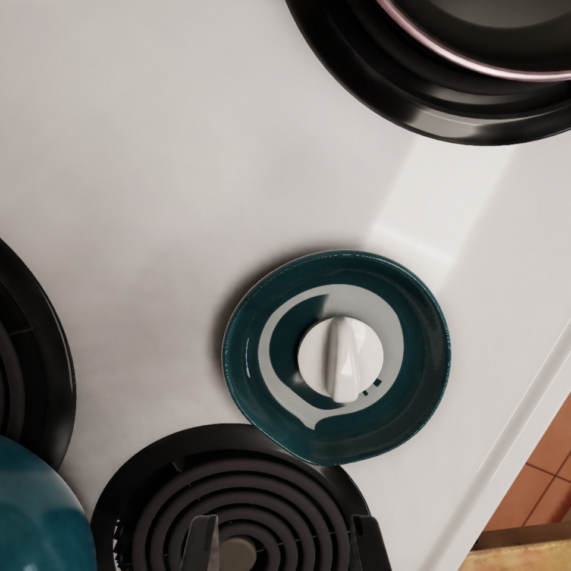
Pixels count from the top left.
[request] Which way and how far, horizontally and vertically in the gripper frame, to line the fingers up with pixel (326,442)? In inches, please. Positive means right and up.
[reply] (1.1, -2.6)
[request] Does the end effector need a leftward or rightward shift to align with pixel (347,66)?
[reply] right
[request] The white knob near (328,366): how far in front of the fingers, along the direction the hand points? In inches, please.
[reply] 4.9
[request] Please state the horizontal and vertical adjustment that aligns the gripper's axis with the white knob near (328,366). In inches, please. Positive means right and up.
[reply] (1.1, -0.6)
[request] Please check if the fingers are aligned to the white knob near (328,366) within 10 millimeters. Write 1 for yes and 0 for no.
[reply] 0
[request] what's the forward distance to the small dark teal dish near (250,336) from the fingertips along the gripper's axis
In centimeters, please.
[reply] 13.3
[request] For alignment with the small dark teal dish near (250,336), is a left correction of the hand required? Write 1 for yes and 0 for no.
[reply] 1
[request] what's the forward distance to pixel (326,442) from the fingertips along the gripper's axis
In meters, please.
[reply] 0.123
